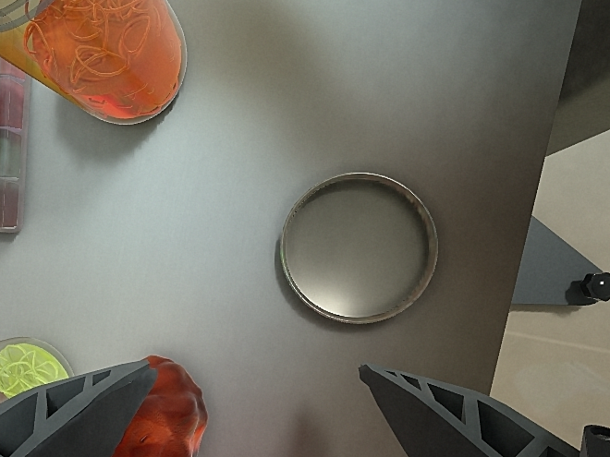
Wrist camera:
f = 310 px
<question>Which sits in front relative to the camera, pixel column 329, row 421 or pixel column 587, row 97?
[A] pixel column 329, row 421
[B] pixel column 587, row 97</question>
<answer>A</answer>
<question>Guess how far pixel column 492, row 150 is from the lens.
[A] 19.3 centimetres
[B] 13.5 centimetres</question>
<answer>A</answer>
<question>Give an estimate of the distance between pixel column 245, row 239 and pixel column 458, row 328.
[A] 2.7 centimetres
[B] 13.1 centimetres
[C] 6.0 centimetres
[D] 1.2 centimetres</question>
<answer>B</answer>
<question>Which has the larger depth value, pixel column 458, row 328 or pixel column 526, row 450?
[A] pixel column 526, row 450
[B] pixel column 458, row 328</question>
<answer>B</answer>
